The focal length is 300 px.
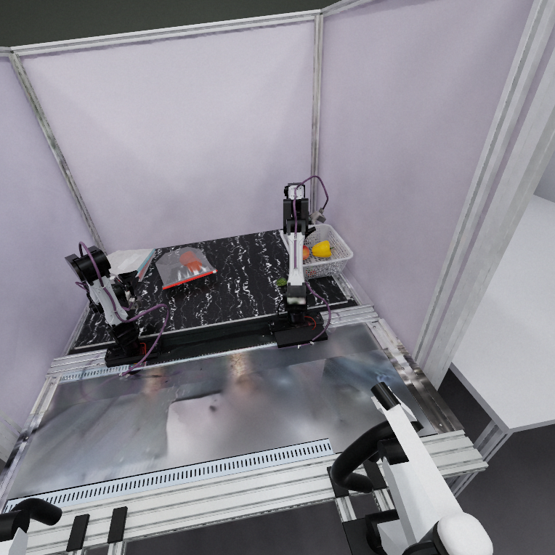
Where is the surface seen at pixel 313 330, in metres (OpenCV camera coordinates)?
(0.124, 0.195, 1.114)

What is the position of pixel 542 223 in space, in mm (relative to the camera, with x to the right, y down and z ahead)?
(1355, -274, 1726)

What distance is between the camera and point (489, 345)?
107.7 centimetres

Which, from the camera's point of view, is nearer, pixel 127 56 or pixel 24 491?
pixel 24 491

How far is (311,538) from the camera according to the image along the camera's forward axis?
1226 millimetres

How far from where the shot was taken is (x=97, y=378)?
3.202 ft

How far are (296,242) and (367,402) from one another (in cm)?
56.6

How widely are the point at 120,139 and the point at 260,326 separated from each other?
1.089 m

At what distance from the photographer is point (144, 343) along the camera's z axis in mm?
1076

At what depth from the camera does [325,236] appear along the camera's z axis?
63.41 inches

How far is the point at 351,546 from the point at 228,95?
1.624 m

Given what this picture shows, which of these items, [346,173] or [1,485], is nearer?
[1,485]

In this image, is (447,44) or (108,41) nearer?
(447,44)

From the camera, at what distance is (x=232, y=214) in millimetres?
1713

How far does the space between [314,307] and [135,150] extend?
1.116 meters

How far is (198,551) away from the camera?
3.878ft

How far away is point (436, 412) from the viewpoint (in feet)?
2.891
